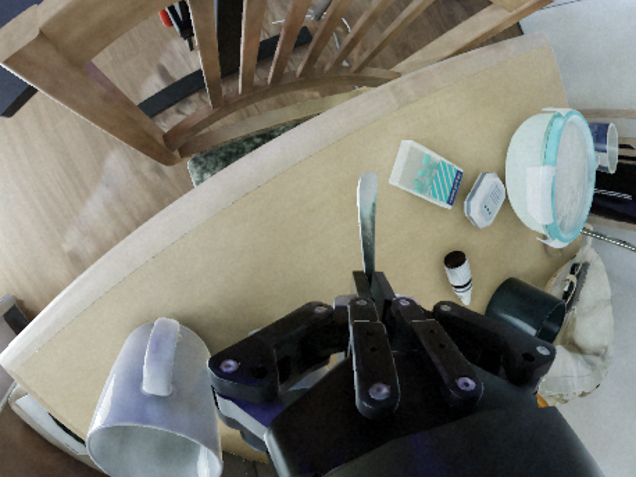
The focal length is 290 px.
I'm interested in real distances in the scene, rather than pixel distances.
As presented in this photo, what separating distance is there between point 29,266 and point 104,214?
44.5cm

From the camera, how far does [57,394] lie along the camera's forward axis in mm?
197

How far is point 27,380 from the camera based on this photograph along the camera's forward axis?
180 millimetres

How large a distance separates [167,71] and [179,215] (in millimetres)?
869

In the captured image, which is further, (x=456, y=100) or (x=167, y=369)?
(x=456, y=100)

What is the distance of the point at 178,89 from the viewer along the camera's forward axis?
0.716 m

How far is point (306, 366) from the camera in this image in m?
0.113

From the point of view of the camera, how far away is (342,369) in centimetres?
8.6

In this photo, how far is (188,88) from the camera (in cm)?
72.5

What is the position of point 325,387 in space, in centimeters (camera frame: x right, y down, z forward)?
(0.2, 4.4, 7.8)

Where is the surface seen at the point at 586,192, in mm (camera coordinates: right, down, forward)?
(371, -65, 277)

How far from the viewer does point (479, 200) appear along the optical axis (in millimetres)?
273

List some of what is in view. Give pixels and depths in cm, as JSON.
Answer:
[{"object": "round food container", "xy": [553, 198], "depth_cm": 22.7}, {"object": "chair", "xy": [61, 35], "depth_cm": 8.5}, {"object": "box", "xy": [424, 171], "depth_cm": 24.5}, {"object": "metal utensil", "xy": [364, 207], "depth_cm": 16.1}, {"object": "tall mug", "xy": [157, 437], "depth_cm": 17.2}]

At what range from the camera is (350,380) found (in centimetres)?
8.0

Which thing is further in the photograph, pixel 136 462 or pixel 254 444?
pixel 254 444

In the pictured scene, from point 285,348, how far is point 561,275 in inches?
22.67

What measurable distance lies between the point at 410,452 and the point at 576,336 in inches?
30.17

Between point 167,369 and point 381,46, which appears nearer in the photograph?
point 167,369
